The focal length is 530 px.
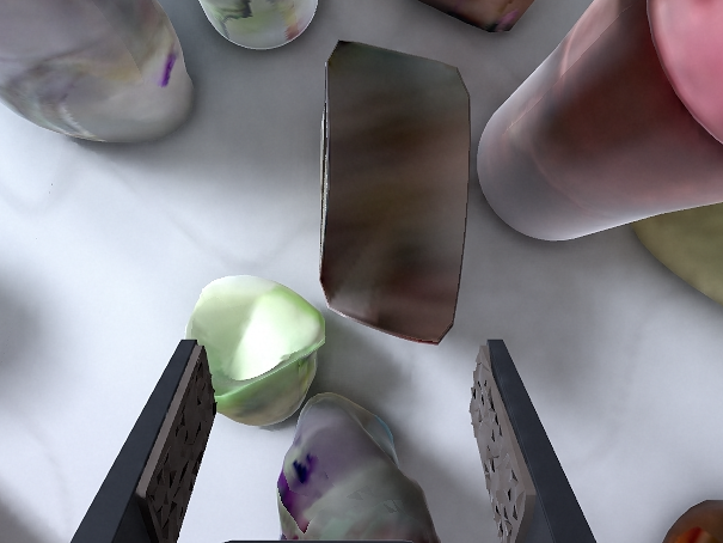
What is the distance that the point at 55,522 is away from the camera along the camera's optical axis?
27.0 centimetres

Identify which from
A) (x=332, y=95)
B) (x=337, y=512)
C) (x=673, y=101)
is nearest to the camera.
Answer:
(x=673, y=101)

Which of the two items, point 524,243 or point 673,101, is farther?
point 524,243

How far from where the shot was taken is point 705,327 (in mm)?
287

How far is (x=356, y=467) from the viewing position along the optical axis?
203 mm

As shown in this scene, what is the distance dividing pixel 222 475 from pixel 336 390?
0.07m

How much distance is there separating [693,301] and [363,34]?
0.753 ft

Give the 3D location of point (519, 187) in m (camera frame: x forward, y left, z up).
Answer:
(0.236, -0.070, 0.037)

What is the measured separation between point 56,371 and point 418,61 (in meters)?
0.24

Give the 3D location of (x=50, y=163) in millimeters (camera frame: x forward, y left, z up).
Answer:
(277, 163, 57)

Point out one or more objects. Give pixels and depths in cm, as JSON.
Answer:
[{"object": "light green container", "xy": [267, 388], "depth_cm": 24.8}, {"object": "dark brown box", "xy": [374, 267], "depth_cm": 16.6}]

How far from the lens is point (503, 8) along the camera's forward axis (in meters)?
0.26

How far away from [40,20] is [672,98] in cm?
19.8

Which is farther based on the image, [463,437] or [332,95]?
[463,437]

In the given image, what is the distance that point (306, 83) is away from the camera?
0.932 feet

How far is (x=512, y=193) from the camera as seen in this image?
24.7cm

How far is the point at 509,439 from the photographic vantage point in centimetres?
11.1

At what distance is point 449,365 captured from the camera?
0.923 ft
